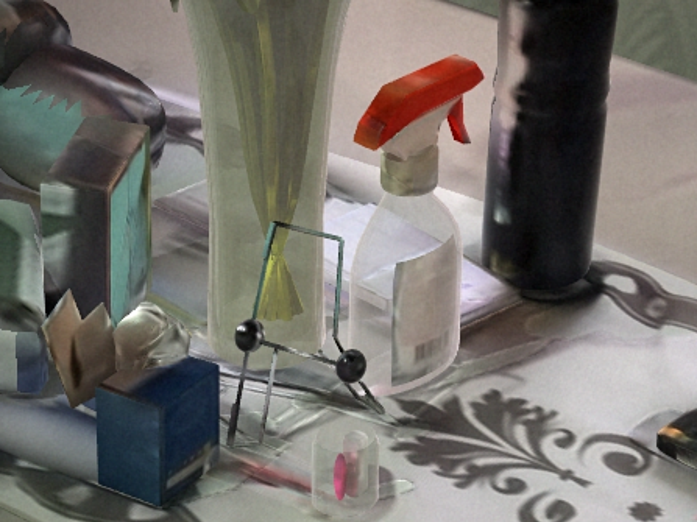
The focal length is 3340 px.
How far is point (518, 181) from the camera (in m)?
2.07
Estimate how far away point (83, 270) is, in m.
1.99
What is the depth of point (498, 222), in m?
2.09
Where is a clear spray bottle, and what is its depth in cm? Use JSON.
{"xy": [409, 284], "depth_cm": 195.5}
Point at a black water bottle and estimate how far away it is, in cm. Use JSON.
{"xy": [559, 156], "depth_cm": 205.9}
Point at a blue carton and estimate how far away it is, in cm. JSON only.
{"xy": [156, 385], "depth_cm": 186.7}
